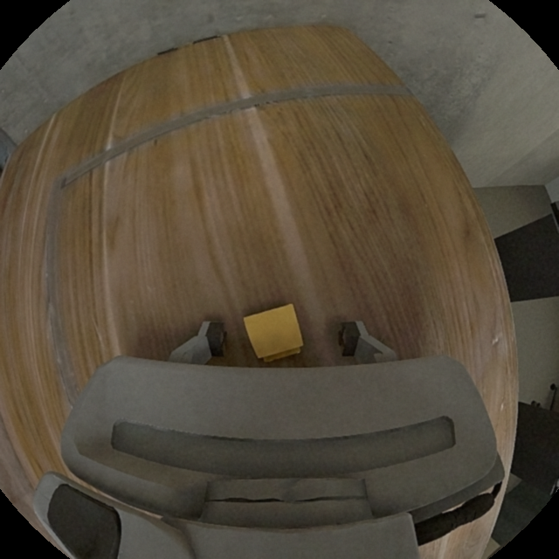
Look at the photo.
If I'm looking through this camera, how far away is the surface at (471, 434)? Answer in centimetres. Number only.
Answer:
6.3
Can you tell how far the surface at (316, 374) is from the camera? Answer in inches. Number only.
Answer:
4.1
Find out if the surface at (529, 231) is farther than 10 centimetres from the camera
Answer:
Yes.
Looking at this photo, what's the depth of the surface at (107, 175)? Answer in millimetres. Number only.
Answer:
199
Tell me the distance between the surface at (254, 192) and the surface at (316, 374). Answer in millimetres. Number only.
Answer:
151
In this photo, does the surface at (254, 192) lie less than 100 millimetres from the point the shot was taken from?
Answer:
No.
